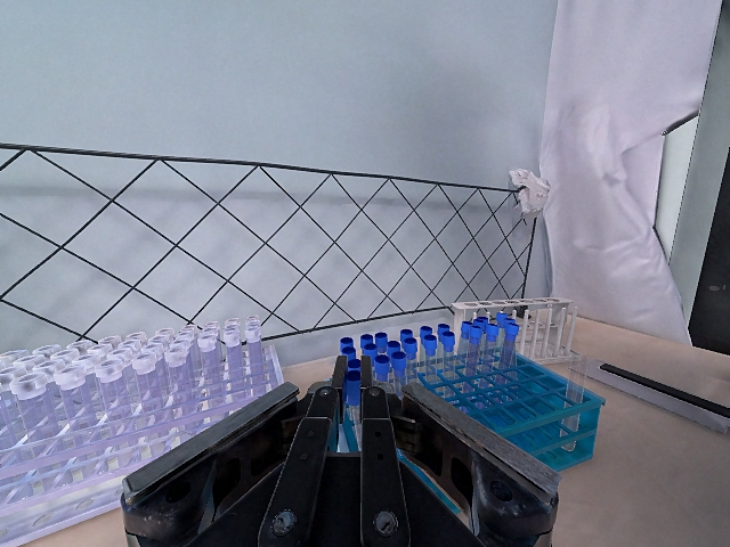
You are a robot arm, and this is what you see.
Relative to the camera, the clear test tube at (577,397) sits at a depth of 8.8 inches.
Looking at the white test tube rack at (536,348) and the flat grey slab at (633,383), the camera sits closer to the flat grey slab.
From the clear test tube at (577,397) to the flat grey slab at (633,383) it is 8.7 inches.
